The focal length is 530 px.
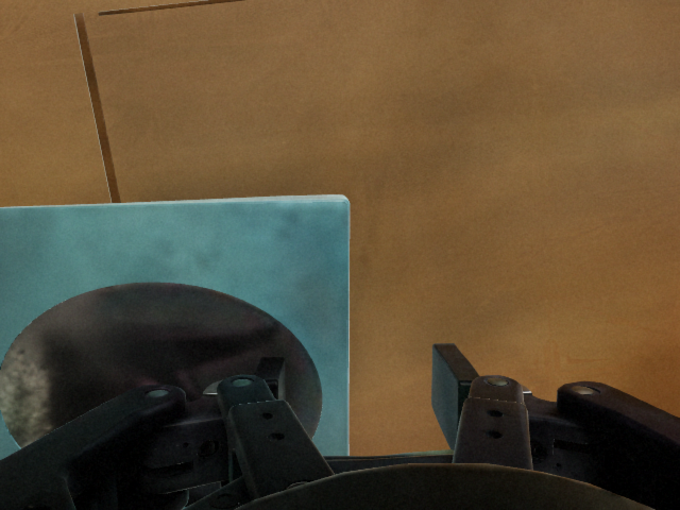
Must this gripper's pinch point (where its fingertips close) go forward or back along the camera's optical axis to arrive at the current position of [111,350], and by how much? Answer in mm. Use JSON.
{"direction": "back", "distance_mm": 19}

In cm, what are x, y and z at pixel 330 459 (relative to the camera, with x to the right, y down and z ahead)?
(-0.2, 3.7, 9.7)

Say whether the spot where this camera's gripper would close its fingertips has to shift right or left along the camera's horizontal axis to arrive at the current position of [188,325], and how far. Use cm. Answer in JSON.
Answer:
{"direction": "left", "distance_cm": 5.1}

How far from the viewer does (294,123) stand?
0.272m

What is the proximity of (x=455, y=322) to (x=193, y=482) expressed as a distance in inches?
7.60

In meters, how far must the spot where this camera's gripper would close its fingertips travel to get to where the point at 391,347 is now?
0.115

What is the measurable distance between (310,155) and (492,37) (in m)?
0.110

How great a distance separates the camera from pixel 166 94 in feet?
0.881

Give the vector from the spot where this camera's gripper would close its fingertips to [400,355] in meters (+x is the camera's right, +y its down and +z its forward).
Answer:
(0.026, 0.017, 0.113)

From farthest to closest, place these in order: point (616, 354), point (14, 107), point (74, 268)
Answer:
point (616, 354) > point (14, 107) > point (74, 268)

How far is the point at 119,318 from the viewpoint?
15.2cm

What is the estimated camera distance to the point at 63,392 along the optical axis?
15.5 centimetres

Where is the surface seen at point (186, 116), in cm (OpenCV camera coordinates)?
(-7.8, -7.1, 27.0)

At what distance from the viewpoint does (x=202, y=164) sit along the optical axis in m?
0.273

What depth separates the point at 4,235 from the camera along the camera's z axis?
0.476 ft

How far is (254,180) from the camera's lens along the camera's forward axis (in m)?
0.274

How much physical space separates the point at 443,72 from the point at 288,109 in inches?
3.21

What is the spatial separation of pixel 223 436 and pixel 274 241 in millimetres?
53

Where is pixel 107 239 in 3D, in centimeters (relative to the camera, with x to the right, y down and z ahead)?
(-6.4, -0.4, 14.6)

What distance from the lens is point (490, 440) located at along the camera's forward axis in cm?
8.6

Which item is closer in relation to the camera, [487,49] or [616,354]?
[487,49]

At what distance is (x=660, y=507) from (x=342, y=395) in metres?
0.080

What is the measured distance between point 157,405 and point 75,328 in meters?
0.055

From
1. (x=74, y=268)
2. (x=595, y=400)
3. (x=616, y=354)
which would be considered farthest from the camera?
(x=616, y=354)

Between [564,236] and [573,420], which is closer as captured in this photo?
[573,420]

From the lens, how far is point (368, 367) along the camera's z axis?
28.7 cm

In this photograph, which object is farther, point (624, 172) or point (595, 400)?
point (624, 172)
